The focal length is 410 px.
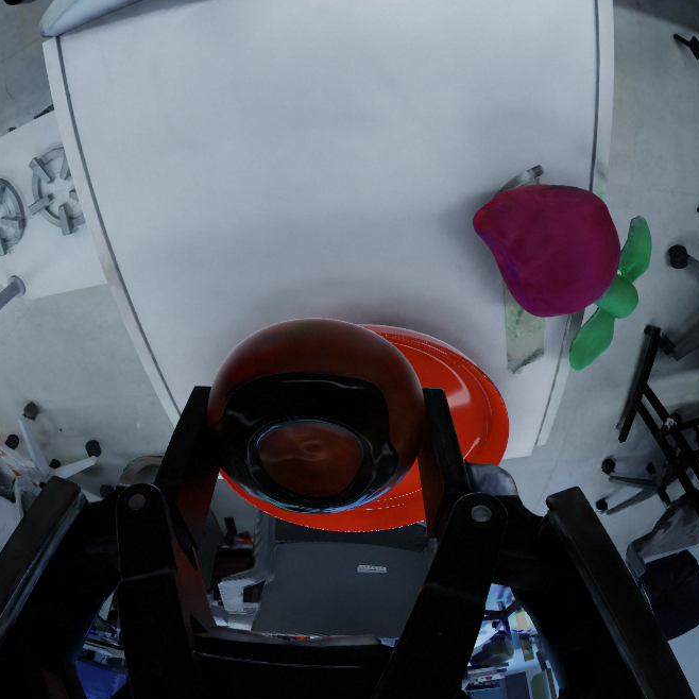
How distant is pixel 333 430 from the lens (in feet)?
0.321

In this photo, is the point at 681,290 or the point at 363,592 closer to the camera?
the point at 363,592

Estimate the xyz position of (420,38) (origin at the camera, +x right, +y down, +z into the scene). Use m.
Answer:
(0.027, -0.122, 0.129)

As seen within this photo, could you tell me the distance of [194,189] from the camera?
16.6 centimetres

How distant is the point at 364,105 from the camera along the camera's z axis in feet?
0.482

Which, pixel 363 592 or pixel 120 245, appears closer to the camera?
pixel 120 245

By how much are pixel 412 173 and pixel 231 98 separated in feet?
0.273

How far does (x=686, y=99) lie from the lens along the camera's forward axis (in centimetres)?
72.8

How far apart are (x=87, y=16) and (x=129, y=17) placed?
0.021 m

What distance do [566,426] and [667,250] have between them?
0.785m

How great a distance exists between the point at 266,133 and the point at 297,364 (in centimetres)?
11.5

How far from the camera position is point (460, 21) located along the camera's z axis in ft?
0.406

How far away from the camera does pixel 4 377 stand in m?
1.318

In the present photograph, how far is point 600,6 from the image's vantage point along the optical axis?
10.9 cm

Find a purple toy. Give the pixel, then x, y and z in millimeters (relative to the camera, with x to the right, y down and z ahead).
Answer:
[546,274], at (77, -29, 148)

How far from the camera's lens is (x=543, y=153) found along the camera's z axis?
156 mm

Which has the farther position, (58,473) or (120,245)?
(58,473)

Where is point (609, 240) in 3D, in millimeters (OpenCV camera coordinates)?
(105, -44, 141)
